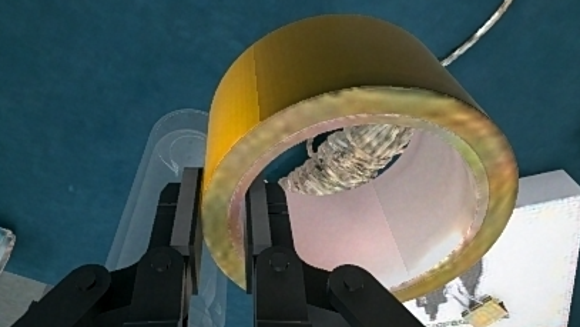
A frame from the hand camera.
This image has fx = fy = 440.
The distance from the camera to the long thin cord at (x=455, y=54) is 0.31 m.
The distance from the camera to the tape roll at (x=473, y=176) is 0.14 m.
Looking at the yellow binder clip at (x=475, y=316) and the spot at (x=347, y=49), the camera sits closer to the spot at (x=347, y=49).
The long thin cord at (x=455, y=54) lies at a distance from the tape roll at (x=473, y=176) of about 0.19 m.
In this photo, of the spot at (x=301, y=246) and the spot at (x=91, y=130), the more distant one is the spot at (x=91, y=130).
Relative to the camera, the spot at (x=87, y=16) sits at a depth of 0.27 m.
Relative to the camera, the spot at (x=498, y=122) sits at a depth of 0.35 m.
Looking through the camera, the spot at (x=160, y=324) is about 0.09 m away.
